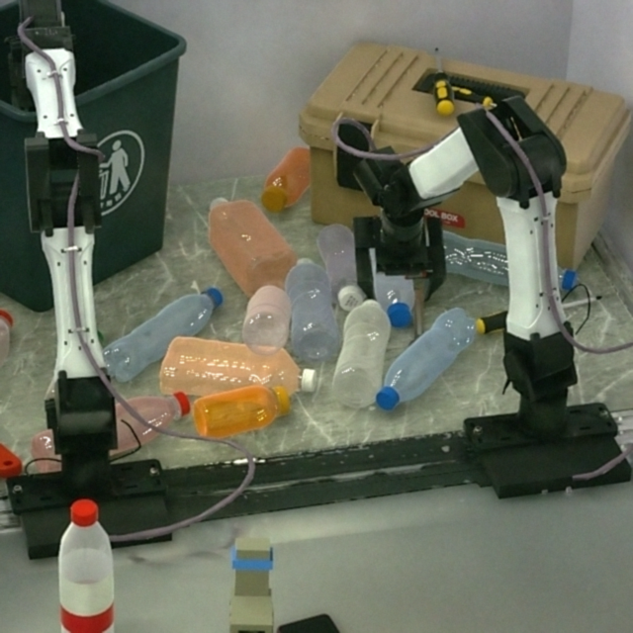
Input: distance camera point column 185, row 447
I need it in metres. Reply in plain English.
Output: Maybe 3.18 meters.
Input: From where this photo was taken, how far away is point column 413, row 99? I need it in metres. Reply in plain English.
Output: It's roughly 3.54 meters from the lens.
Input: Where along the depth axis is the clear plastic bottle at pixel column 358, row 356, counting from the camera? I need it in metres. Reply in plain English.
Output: That's 3.25 meters.
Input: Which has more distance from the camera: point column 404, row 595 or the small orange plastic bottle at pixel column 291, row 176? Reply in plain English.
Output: It would be the small orange plastic bottle at pixel column 291, row 176.
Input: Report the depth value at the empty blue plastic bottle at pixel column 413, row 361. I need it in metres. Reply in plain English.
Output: Approximately 3.26 meters.
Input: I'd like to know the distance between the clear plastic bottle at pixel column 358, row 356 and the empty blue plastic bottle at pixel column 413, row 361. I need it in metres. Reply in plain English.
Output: Looks like 0.08 meters.
